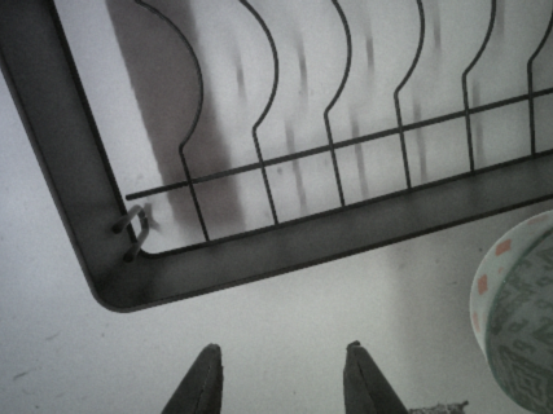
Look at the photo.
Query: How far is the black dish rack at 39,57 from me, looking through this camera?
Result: Roughly 13.4 cm
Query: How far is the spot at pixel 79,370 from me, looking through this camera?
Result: Roughly 22.3 cm
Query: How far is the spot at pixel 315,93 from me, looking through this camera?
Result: Roughly 19.8 cm
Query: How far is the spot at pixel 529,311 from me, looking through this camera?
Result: Roughly 23.1 cm
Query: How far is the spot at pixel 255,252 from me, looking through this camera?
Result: Roughly 16.0 cm
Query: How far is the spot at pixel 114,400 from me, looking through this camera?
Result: Roughly 23.0 cm
